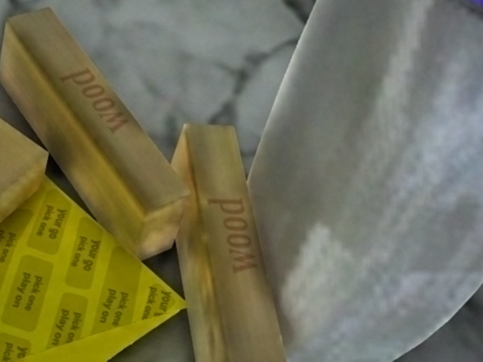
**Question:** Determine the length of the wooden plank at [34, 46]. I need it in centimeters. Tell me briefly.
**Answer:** Around 7.9 centimeters long.

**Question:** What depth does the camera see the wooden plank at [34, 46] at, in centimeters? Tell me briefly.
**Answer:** It's roughly 31.7 centimeters from the lens.

